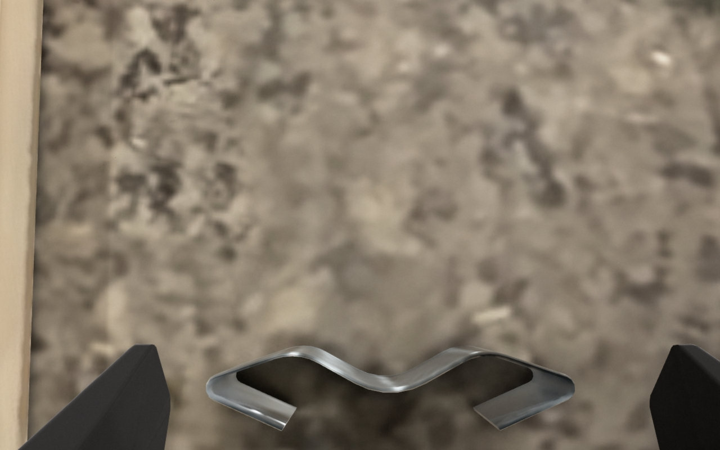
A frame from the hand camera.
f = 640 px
What's the depth of the small bent metal strip near (274, 415) in this frame (cm)? Roughly 11.0 centimeters.
Estimate depth: the surface at (14, 63). Answer in cm. Roughly 12.6 centimeters.
Range to the surface at (60, 442) (cm)? Roughly 6.9 centimeters.
How far from the camera would you say the surface at (15, 302) is (cm)? Roughly 12.3 centimeters.
Between the surface at (211, 396) and the small bent metal strip near (274, 415), how far is it (cm)? Roughly 1.2 centimeters.
Which has the larger distance to the camera, the surface at (211, 396) or the surface at (17, 0)? The surface at (17, 0).
What's the camera's distance to the surface at (561, 379) (cm)? Roughly 10.9 centimeters.
